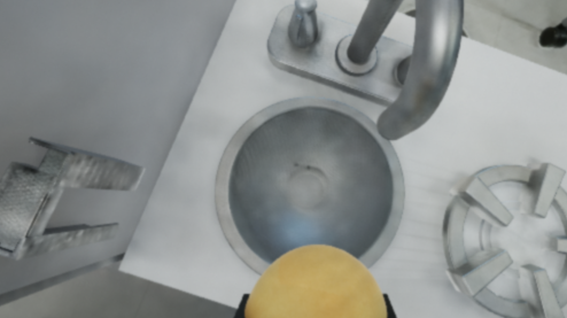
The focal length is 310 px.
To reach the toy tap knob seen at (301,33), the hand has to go left.
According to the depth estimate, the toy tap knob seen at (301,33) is 247 millimetres from the camera.
